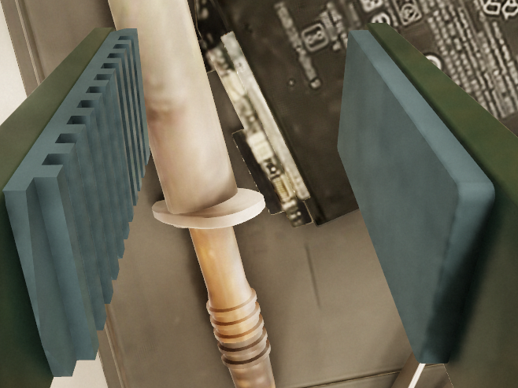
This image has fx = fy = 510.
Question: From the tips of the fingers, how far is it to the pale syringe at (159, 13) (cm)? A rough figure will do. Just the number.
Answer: 3

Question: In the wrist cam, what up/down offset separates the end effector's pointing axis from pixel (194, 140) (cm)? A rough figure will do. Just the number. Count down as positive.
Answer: 2

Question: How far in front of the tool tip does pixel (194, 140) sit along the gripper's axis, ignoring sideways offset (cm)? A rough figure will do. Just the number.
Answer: 2

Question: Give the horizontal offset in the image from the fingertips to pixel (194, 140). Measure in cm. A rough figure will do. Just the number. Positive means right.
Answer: -1

